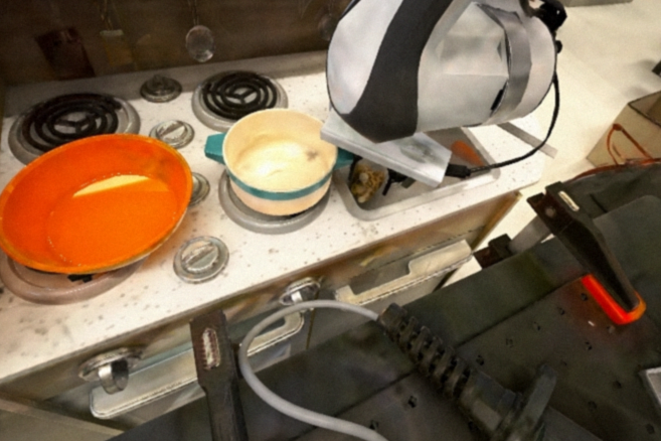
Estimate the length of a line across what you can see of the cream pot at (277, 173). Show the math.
True size ≈ 13.0 cm
Edges: (240, 118), (319, 200)
Size in pixels = √((319 − 240)² + (200 − 118)²) = 114 px
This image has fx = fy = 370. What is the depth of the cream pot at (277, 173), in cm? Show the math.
Depth = focal length × true size ÷ size in pixels = 370 × 13.0 ÷ 114 = 42.2 cm
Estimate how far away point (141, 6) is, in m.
0.488
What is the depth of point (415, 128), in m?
0.253
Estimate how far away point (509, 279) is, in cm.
27.9
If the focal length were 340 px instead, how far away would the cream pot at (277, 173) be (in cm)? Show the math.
Depth = focal length × true size ÷ size in pixels = 340 × 13.0 ÷ 114 = 38.8 cm
